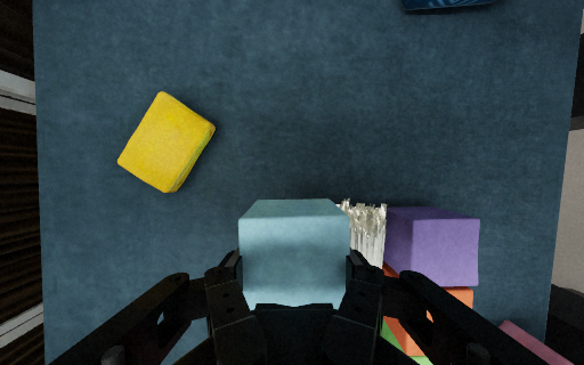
(1) how much farther is the yellow sponge at (160,163) compared to the spot at pixel (362,277)
(1) 5.2 inches (2) 10.5 inches
Solution: 1
(2) I'm trying to tell which is farther from the camera, the spot at pixel (420,181) or the spot at pixel (327,238).
(1) the spot at pixel (420,181) (2) the spot at pixel (327,238)
Solution: 1
(3) How far back from the lens is the spot at pixel (289,226)?
(1) 4.8 inches (2) 2.7 inches (3) 8.5 inches (4) 15.1 inches
Solution: 1
(4) what depth is the spot at pixel (509,108) at
(1) 4.8 inches (2) 10.4 inches
Solution: 2
